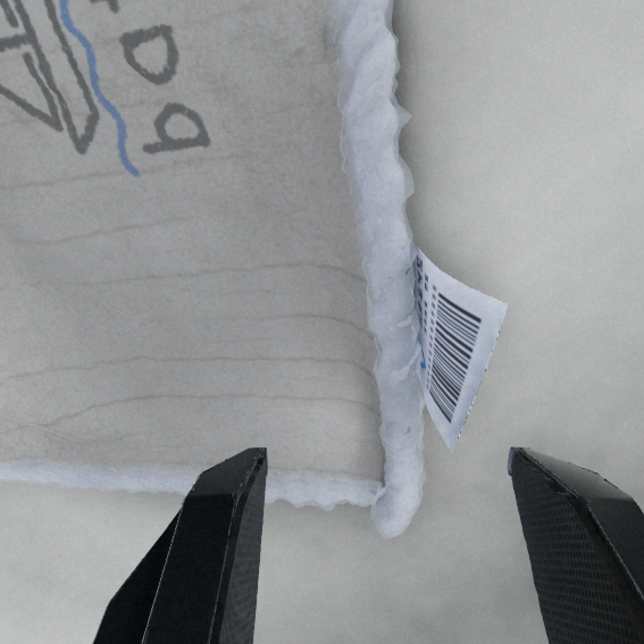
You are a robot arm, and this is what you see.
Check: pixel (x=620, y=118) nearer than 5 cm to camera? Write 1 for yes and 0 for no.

0

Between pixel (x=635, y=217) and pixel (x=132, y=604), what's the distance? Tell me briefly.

Pixel (x=635, y=217) and pixel (x=132, y=604) sit about 10.0 cm from each other.

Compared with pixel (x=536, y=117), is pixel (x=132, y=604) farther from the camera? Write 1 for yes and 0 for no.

0

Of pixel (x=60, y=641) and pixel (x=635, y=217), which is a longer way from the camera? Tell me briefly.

Given pixel (x=60, y=641) and pixel (x=635, y=217), the farther one from the lens is pixel (x=60, y=641).

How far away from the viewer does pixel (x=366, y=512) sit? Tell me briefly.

The distance from the camera to pixel (x=366, y=512) is 17.4 cm.

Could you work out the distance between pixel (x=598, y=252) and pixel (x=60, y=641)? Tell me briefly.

The real-world distance between pixel (x=598, y=252) and pixel (x=60, y=641) is approximately 29.8 cm.

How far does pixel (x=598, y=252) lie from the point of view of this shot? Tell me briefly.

Pixel (x=598, y=252) sits 11.3 cm from the camera.

